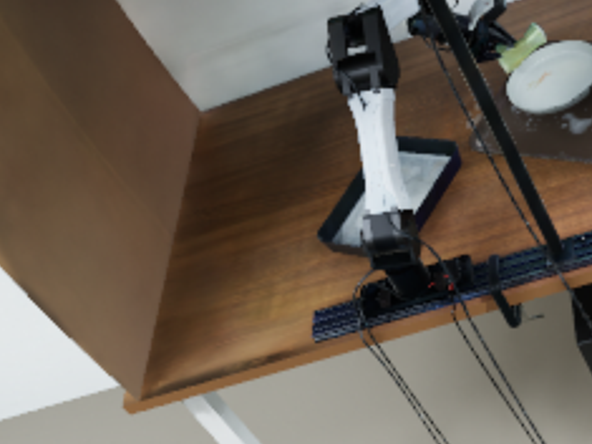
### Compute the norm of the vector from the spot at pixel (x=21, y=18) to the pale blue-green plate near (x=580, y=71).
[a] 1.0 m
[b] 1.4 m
[a] 1.0 m

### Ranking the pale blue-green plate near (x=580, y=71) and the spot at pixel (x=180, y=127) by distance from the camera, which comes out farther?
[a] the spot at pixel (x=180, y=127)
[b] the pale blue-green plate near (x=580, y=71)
[a] the spot at pixel (x=180, y=127)

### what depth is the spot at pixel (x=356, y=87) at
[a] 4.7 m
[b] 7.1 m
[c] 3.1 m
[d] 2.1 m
[d] 2.1 m

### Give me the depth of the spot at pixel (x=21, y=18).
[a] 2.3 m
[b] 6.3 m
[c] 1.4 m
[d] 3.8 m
[a] 2.3 m

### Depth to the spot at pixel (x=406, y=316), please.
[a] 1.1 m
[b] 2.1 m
[b] 2.1 m

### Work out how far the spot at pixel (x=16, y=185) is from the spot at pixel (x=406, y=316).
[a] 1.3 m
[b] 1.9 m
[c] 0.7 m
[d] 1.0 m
[c] 0.7 m

